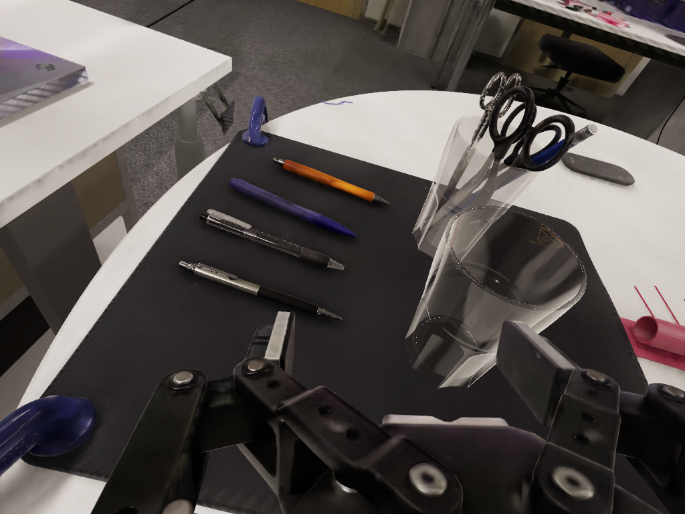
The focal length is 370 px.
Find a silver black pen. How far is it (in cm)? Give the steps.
Location: (306, 308)
Opposite edges: (179, 262), (341, 318)
Span in pixels = sqrt((341 - 179)**2 + (318 - 262)**2) = 171 px
Real span ~ 13.2 cm
Depth = focal length * real span / span in pixels = 370 * 13.2 / 171 = 28.6 cm
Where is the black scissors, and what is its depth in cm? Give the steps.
Location: (524, 157)
Opposite edges: (492, 110), (561, 159)
Span in pixels = sqrt((561 - 492)**2 + (159 - 110)**2) = 85 px
Real span ~ 6.0 cm
Depth = focal length * real span / span in pixels = 370 * 6.0 / 85 = 26.1 cm
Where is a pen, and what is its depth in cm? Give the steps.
Location: (306, 253)
Opposite edges: (201, 213), (343, 267)
Span in pixels = sqrt((343 - 201)**2 + (267 - 213)**2) = 152 px
Real span ~ 13.3 cm
Depth = focal length * real span / span in pixels = 370 * 13.3 / 152 = 32.4 cm
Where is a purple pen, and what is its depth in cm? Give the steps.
Location: (332, 227)
Opposite edges: (230, 181), (355, 236)
Span in pixels = sqrt((355 - 230)**2 + (236 - 181)**2) = 137 px
Real span ~ 13.1 cm
Depth = focal length * real span / span in pixels = 370 * 13.1 / 137 = 35.4 cm
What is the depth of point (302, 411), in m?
0.08
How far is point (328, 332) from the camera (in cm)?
28.4
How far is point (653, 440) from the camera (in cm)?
10.3
